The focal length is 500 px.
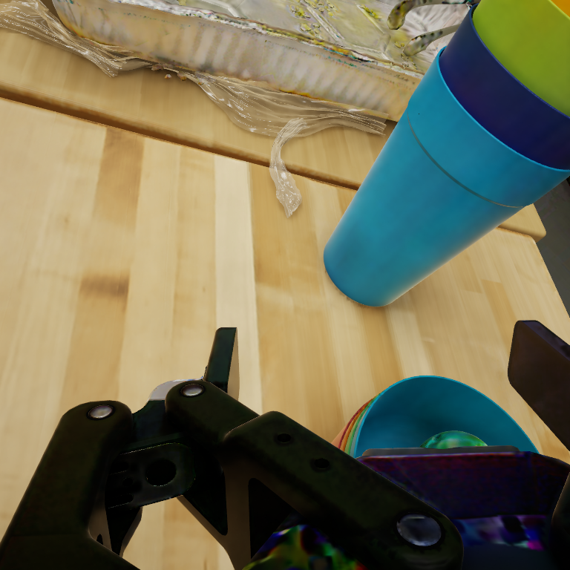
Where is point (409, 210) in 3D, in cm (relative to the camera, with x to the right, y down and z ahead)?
(7.0, -4.2, 28.2)

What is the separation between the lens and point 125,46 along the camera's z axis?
0.39m

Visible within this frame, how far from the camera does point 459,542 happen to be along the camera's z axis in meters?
0.07

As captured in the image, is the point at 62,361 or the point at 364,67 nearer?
the point at 62,361

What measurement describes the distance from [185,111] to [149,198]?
0.10m

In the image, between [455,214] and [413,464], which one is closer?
[413,464]

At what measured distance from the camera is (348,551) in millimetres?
71

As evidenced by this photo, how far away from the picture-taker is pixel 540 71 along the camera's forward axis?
0.21m

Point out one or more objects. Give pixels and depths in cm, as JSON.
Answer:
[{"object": "cling film", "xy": [301, 118], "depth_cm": 44.4}, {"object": "navy tumbler", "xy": [477, 67], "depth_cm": 22.5}]

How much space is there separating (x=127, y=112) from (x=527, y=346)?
0.33m

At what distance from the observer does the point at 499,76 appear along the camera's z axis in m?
0.22

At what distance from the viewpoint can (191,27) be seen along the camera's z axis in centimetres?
38.0

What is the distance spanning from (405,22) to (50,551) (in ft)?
2.46

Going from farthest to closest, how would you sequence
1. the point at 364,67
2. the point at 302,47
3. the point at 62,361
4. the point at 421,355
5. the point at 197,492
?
1. the point at 364,67
2. the point at 302,47
3. the point at 421,355
4. the point at 62,361
5. the point at 197,492

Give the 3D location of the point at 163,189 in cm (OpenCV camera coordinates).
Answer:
(-8.3, -6.5, 34.4)

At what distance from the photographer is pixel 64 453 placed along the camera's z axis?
91mm

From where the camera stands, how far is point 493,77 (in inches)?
8.69

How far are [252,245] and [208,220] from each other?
0.113 feet
